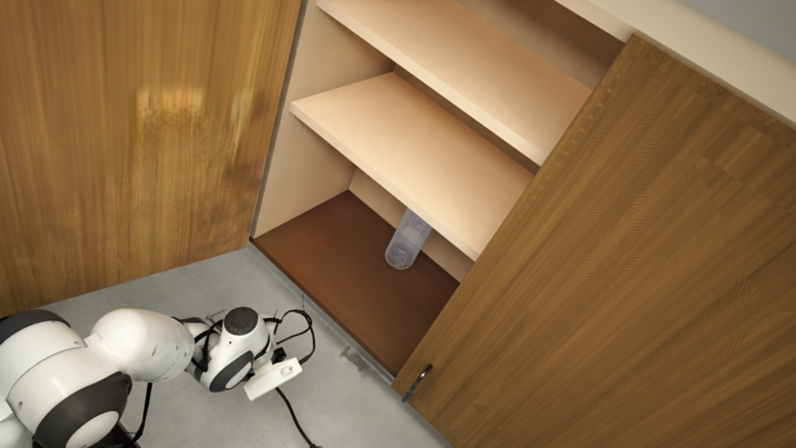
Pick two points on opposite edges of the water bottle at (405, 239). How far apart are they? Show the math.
Physical span ≈ 7.1 cm
Edges: (394, 233), (420, 248)
Span in the image = sqrt((420 - 394)^2 + (248 - 233)^2) = 30 px
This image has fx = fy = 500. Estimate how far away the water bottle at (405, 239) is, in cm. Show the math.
Depth = focal length * physical span / span in the image = 500 * 7.1 / 30 = 118.3 cm
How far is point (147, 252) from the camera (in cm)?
94.1
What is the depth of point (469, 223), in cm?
83.4
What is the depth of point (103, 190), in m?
0.783
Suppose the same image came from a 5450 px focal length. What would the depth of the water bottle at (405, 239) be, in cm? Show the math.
Depth = focal length * physical span / span in the image = 5450 * 7.1 / 30 = 1289.8 cm
